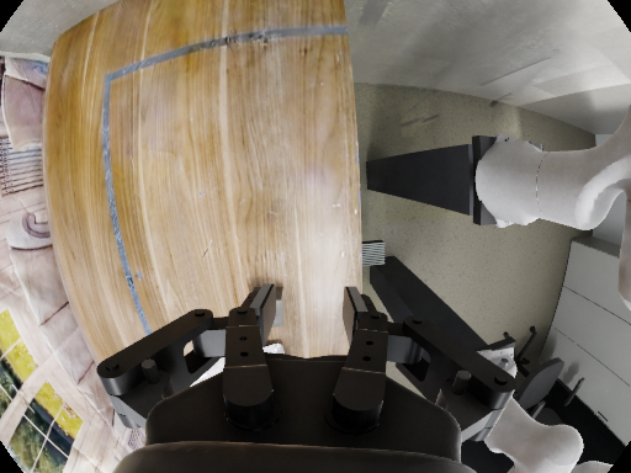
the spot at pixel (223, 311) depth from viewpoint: 46.1 cm
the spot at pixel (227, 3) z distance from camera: 32.4 cm
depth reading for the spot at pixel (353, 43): 72.5 cm
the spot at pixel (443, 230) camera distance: 133.1 cm
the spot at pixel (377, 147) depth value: 121.1 cm
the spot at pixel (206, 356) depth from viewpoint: 10.0 cm
